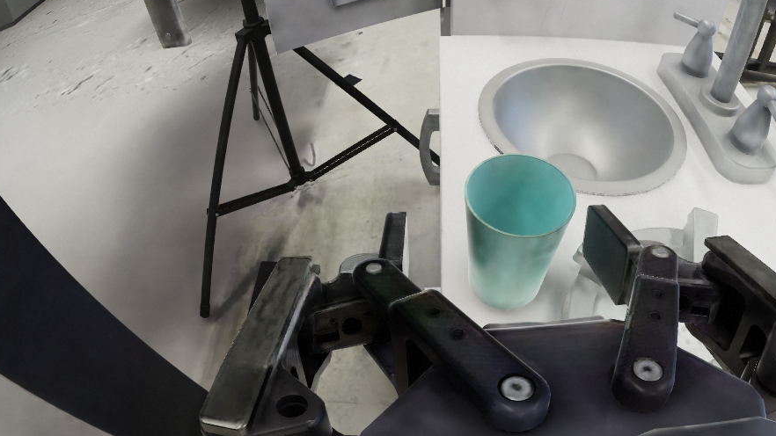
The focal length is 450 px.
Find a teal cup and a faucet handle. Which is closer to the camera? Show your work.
Teal cup: at (520, 228), depth ≈ 22.8 cm
Faucet handle: at (702, 54), depth ≈ 32.4 cm
Compare the depths: 22.8 < 32.4
Closer to the camera: teal cup
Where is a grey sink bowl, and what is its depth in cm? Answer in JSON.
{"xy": [545, 106], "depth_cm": 38.9}
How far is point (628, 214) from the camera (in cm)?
25.7
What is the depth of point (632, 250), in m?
0.128
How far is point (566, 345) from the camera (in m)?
0.089
